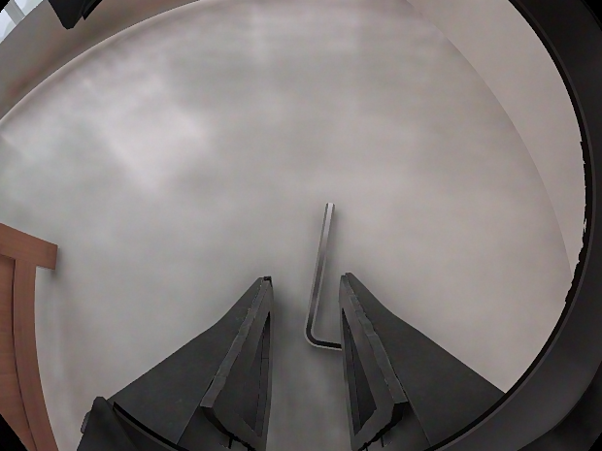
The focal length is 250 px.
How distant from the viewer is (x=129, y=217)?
11.9cm

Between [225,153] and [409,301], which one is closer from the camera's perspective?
[409,301]

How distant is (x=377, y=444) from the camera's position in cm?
4.6

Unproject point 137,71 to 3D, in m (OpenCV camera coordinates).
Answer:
(-0.146, -0.139, 0.164)

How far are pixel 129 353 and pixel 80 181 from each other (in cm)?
12.4

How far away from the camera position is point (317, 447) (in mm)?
82

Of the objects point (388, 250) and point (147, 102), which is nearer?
point (388, 250)

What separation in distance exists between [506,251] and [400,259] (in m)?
0.07

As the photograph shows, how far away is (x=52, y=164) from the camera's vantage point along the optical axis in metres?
0.14

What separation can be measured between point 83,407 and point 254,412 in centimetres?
12.7

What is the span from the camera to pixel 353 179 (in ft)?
0.39

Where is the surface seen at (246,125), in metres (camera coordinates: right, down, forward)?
(-0.031, -0.056, 0.133)

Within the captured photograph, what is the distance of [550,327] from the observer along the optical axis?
89mm

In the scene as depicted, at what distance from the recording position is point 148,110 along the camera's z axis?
0.14 m

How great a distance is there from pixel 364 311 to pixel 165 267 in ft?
0.31

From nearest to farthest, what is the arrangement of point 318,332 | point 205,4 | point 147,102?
1. point 318,332
2. point 147,102
3. point 205,4

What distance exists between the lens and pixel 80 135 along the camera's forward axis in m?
0.14
